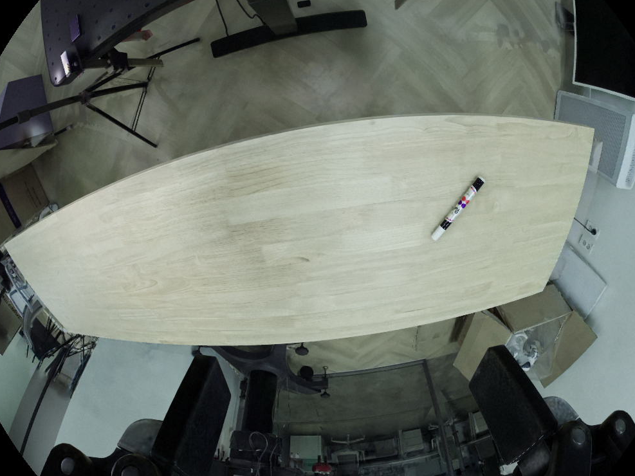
What is the direct line distance between the black tripod stand at (89, 90) and pixel (276, 359)? Answer: 170.7 centimetres
What distance is there between pixel (397, 31) and pixel (215, 70)? Answer: 74.5 centimetres
Range to the black tripod stand at (89, 90)? Answer: 46.6 centimetres
is pixel (276, 359) further away than 290 centimetres from cam Answer: no
Is pixel (397, 31) at a shallower depth than pixel (348, 345)? Answer: yes
Pixel (408, 293) from pixel (348, 345), distance? Answer: 148.5 centimetres
